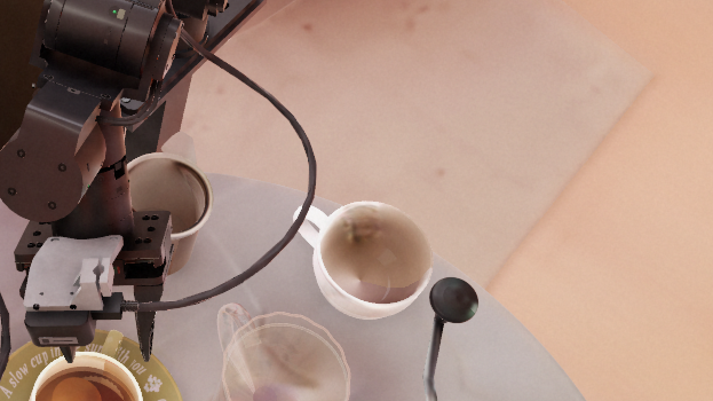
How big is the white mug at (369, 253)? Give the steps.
Actual size ≈ 10.4 cm
Opposite edges: (351, 202), (392, 315)
Apparent size = √((392 - 351)² + (315 - 202)²) = 120 px
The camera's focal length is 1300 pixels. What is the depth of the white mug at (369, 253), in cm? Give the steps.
Depth = focal length × actual size / apparent size = 1300 × 10.4 / 120 = 112.7 cm
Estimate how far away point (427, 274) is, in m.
1.114
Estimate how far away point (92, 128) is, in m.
0.814
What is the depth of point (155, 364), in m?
1.086
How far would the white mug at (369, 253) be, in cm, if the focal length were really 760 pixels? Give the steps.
Depth = focal length × actual size / apparent size = 760 × 10.4 / 120 = 65.9 cm
